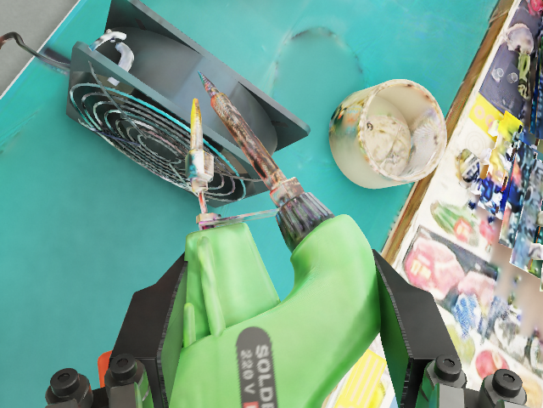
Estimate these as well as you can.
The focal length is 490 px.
- depth reading for the round container at (402, 133): 43 cm
- camera-to-green soldering gun at (333, 257) distance: 16 cm
- nearest pick (the point at (82, 331), the point at (132, 30)): the point at (132, 30)
- the point at (510, 104) distance to camera: 47 cm
- camera proximity the point at (284, 347) vs the point at (294, 157): the point at (284, 347)
- more distant: the point at (53, 54) or the point at (405, 129): the point at (405, 129)
